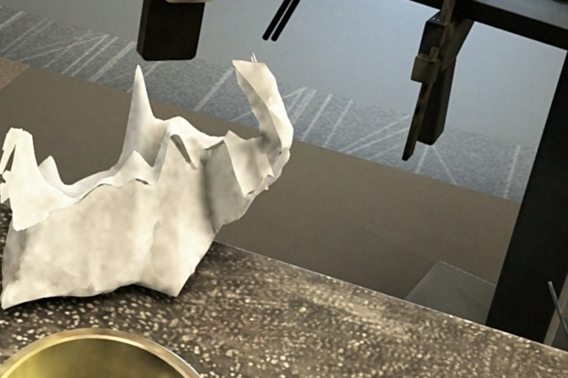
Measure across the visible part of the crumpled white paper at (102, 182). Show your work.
True size: about 12.7 cm
Endpoints: (0, 189), (281, 170)
Apparent size = sqrt((281 - 0)^2 + (189 - 170)^2) = 282 px
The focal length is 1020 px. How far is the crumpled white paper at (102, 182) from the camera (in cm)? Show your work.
Distance = focal length * true size / apparent size = 1020 * 12.7 / 282 = 45.9 cm
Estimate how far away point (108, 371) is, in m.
0.340
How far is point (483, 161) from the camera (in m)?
2.206
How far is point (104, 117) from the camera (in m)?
2.184
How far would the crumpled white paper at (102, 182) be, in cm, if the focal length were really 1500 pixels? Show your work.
Distance = focal length * true size / apparent size = 1500 * 12.7 / 282 = 67.6 cm
